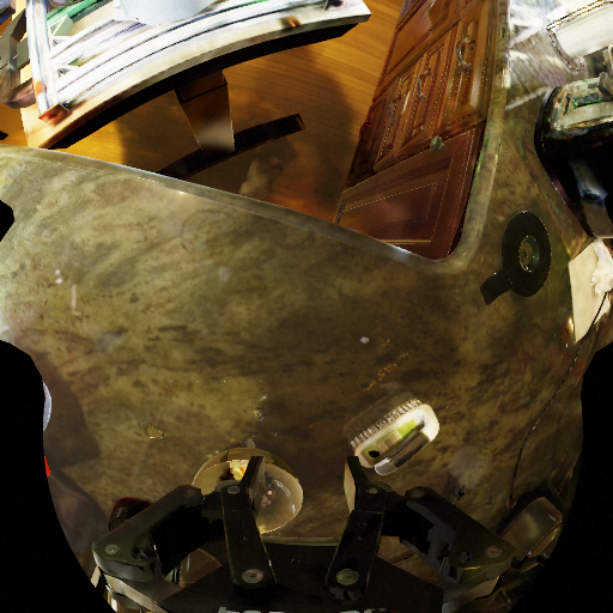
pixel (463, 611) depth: 60mm
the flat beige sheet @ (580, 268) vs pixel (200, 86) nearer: the flat beige sheet @ (580, 268)
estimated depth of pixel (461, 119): 420mm
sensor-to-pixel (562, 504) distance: 439mm
